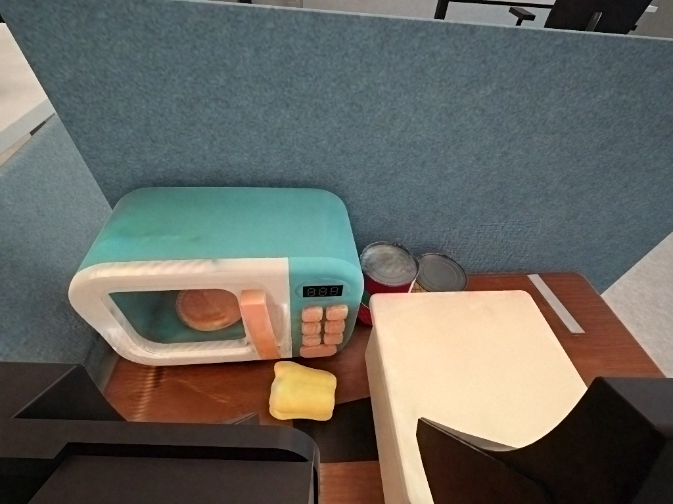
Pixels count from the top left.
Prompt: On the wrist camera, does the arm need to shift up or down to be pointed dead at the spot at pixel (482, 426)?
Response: down

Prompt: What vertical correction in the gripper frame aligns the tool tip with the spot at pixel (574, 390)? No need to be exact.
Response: 5 centimetres down

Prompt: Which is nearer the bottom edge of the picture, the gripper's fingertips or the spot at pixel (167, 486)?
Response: the spot at pixel (167, 486)

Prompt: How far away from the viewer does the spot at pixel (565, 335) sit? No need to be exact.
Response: 38 centimetres

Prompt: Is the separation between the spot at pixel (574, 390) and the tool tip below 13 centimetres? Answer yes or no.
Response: no

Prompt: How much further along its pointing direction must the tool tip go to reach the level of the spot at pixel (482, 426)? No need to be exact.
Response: 4 centimetres

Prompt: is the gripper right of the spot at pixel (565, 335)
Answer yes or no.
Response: no

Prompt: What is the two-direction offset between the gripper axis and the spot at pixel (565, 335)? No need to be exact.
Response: 27 centimetres to the right, 10 centimetres down

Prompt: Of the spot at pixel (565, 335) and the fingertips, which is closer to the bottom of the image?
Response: the fingertips

